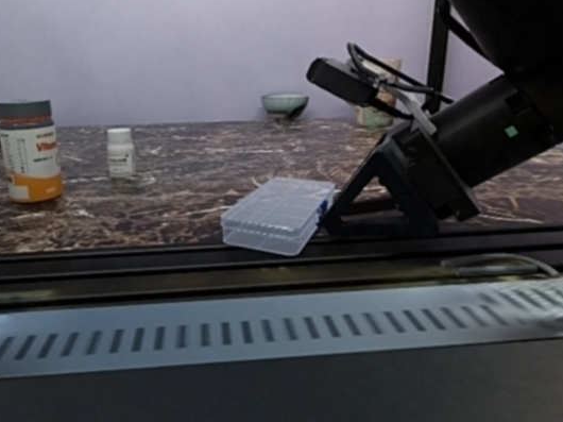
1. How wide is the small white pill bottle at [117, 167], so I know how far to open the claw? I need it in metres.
0.032
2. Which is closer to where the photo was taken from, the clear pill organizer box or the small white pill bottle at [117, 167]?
clear pill organizer box
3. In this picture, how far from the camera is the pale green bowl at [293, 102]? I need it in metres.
0.925
